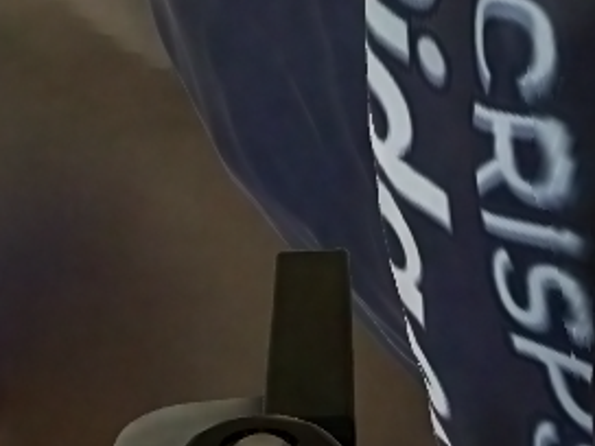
(1) How far from the camera would you say point column 453, row 51 is (inches)? Leave out the unit.
Solution: 8.9
(2) Who is nearer to the camera, point column 469, row 298 or point column 342, row 156?
Solution: point column 469, row 298
(3) Estimate the distance that separates point column 342, row 156 and point column 453, row 51. Answer in inches. Leave out the unit.
Solution: 4.8
(4) Tell me how far into the scene point column 29, row 165 sits, measured from the camera. Answer in inches. Leave out the unit.
Solution: 19.9
(5) Could you tell me how far apart point column 64, row 263 and point column 29, row 165 really are (inches)? Leave out the unit.
Solution: 1.2
(6) Compute the depth of point column 84, row 403 in camera coordinates. Answer in inches. Leave out the unit.
Solution: 19.3
(7) Depth of point column 64, row 263 from the viewer (inches)? Leave out the unit.
Solution: 19.9
